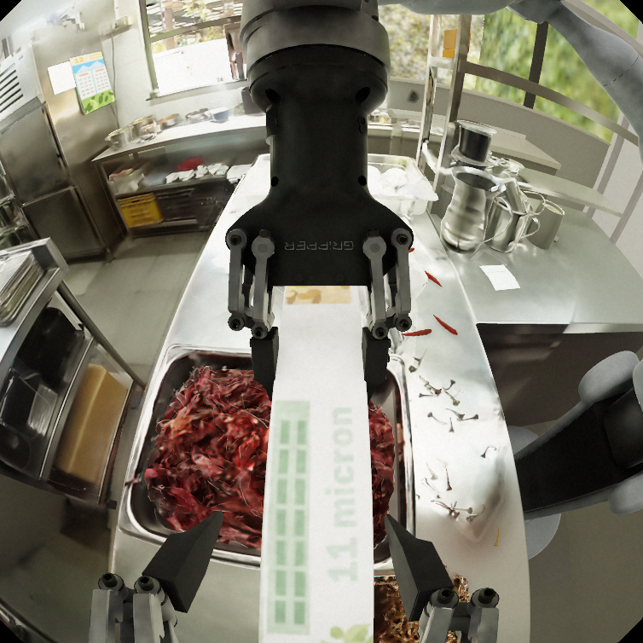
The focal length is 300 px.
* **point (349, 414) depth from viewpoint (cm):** 15.7
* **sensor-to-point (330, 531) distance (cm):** 11.9
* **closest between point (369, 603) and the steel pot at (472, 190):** point (369, 603)
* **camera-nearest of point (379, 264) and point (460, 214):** point (379, 264)
